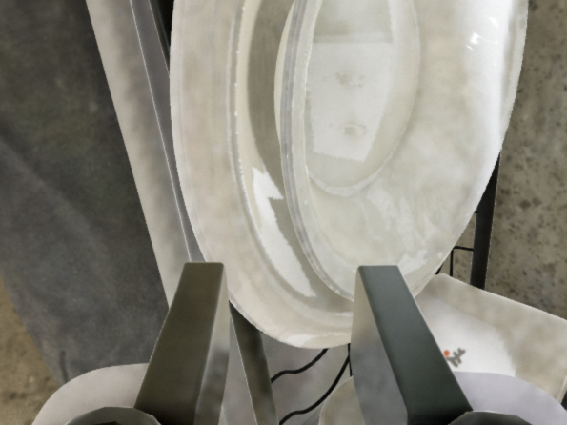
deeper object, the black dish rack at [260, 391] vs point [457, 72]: point [457, 72]
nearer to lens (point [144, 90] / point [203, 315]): point [203, 315]
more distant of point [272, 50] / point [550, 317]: point [550, 317]
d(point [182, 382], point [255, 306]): 98 mm
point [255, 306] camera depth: 155 mm
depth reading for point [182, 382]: 57 mm
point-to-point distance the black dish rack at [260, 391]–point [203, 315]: 153 mm
